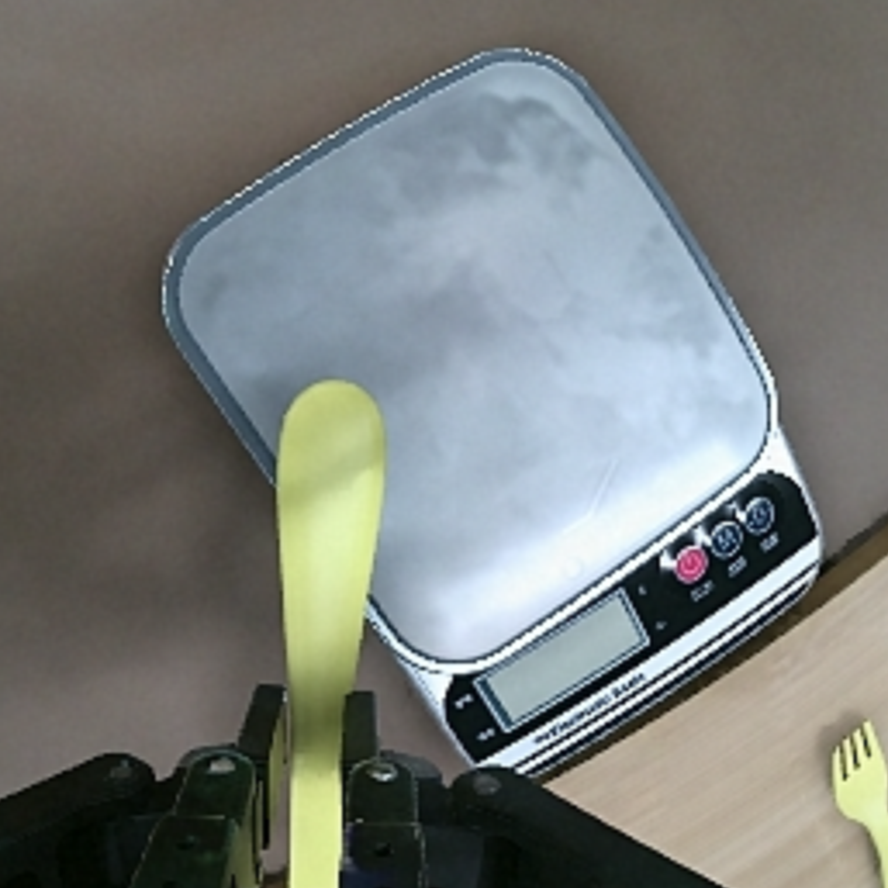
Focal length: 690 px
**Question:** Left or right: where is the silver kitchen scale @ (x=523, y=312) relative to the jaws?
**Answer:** Right.

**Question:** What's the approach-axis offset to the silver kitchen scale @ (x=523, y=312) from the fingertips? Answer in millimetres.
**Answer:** 29mm.

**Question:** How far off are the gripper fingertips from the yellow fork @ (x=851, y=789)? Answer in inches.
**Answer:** 8.6in.

